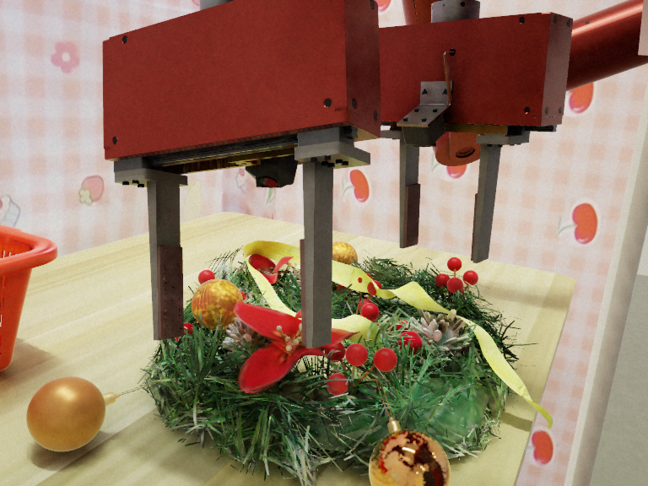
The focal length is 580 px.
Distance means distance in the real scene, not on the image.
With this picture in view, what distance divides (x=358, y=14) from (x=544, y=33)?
0.161 meters

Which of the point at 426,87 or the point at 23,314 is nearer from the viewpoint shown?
the point at 426,87

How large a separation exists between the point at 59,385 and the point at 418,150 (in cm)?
32.6

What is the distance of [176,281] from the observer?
0.349 m

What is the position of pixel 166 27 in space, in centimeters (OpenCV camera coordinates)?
(-8.8, -12.1, 32.5)

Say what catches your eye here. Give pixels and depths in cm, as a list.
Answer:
- green wreath (245,388): 36.4 cm
- shiny gold ornament (394,450): 32.7 cm
- yellow ribbon (410,294): 45.7 cm

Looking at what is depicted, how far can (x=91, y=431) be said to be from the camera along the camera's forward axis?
367mm

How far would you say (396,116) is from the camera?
1.531 ft

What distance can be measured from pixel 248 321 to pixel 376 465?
130 millimetres

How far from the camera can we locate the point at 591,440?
930mm

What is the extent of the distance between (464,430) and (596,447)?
2.197 ft

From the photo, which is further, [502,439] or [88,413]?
[502,439]

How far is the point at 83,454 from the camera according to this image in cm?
37.4

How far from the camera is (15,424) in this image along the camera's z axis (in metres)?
0.400

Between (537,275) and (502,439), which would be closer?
(502,439)

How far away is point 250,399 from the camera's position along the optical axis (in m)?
0.395

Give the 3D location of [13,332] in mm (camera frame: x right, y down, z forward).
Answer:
(-245, 71, 455)

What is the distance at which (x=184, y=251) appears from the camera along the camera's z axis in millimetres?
804
